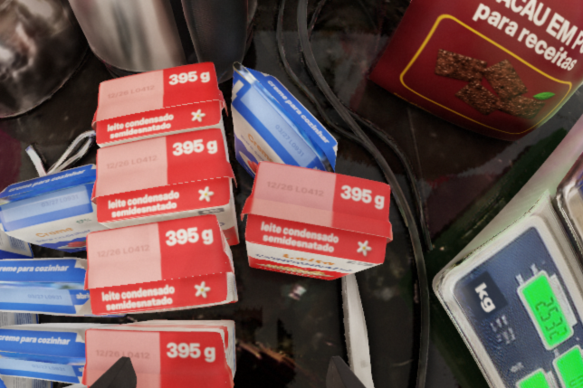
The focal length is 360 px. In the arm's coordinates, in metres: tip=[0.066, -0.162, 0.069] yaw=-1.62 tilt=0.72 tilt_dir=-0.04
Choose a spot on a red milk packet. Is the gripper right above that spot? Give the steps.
Red milk packet: at (351, 231)
Spot straight below the gripper: (241, 336)
Offset right in the picture: about 0.053 m
Offset up in the picture: about 0.057 m
Picture right, in the arm's axes = (cos(yaw), sin(yaw)) = (cos(-1.62), sin(-1.62)) = (-0.049, -0.999)
Picture up, in the arm's axes = (-sin(yaw), cos(yaw)) = (0.999, -0.049)
Move = offset right * picture right + offset up * picture up = 0.053 * (-0.049, -0.999) + 0.057 * (0.999, -0.049) = (0.054, -0.056) m
New position = tip + move = (0.066, -0.162) + (0.054, -0.056) = (0.120, -0.218) m
Distance to move = sqrt(0.054^2 + (-0.056)^2) = 0.078 m
Lined up (within 0.02 m)? 0.078 >= 0.02, so no
